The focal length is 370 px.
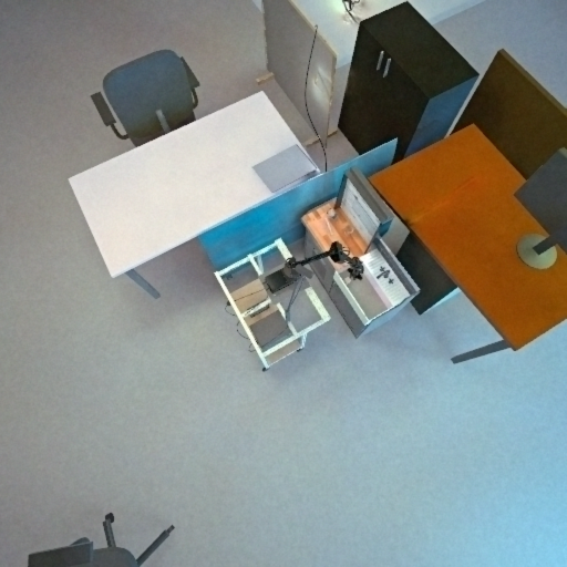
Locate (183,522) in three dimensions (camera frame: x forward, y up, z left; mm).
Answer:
(2212, -1410, 592)

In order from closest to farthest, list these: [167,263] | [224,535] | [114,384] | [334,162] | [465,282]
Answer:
[465,282] → [224,535] → [114,384] → [167,263] → [334,162]

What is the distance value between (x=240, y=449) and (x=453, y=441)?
4.345 ft

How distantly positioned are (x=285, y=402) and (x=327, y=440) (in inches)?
13.62

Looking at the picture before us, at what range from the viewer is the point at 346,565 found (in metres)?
2.128

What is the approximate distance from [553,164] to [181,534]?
2.732m

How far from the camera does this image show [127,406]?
2.429 meters

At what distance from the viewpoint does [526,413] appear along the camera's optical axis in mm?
2373

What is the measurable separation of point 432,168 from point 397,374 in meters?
1.302

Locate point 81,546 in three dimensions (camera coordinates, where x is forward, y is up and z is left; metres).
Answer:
(1.584, -1.113, 0.855)

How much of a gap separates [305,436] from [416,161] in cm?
179.6

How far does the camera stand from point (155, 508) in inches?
88.06

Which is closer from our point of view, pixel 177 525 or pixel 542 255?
pixel 542 255

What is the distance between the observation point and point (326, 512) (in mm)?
2215

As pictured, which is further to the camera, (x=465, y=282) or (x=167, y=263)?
(x=167, y=263)

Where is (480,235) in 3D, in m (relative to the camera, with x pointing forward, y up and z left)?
(1.999, 0.257, -1.050)

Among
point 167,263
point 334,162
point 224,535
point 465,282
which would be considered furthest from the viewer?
point 334,162

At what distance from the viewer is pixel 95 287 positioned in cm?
270.1

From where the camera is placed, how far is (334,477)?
227.3cm

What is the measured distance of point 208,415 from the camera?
2402mm

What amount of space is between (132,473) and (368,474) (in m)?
1.445

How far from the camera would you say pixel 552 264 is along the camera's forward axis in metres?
1.930

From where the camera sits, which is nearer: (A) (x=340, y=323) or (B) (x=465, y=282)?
(B) (x=465, y=282)
